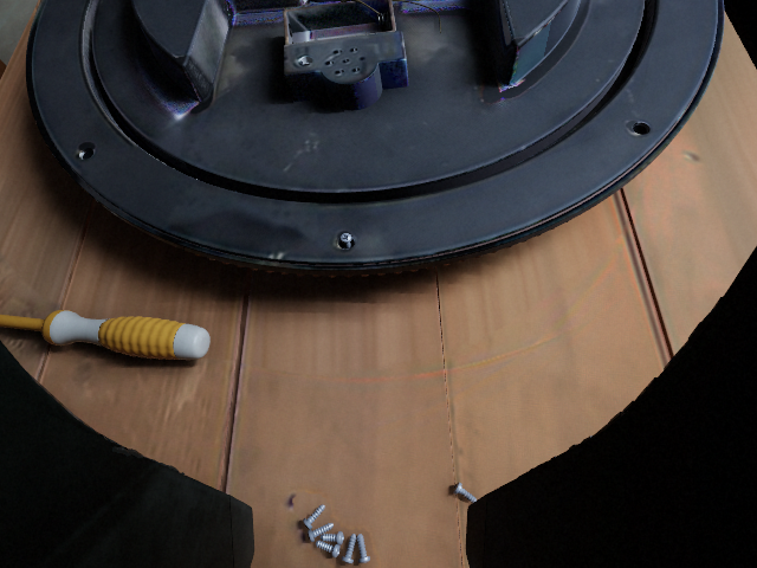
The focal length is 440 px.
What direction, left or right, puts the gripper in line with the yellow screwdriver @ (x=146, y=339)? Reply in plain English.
For alignment with the yellow screwdriver @ (x=146, y=339), the direction of travel is left.
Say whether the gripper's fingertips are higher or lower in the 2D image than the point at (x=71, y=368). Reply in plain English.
In the 2D image, the gripper's fingertips appear lower than the point at (x=71, y=368).
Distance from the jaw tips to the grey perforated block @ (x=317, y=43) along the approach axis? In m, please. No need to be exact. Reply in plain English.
For the fingertips to be even with the grey perforated block @ (x=317, y=43), the arm must advance 0.14 m.
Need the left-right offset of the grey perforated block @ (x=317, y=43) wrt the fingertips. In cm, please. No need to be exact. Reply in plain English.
With respect to the gripper tips, the lateral displacement of the grey perforated block @ (x=317, y=43) is 2 cm left.
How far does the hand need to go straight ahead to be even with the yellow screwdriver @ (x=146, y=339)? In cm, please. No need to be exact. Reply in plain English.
Counting only the direction the gripper points, the yellow screwdriver @ (x=146, y=339) is ahead of the jaw tips by 9 cm.
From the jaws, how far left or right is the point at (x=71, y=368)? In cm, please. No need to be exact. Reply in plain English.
The TCP must translate sideways to align with the point at (x=71, y=368), by 14 cm left.
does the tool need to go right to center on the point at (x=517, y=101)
Yes
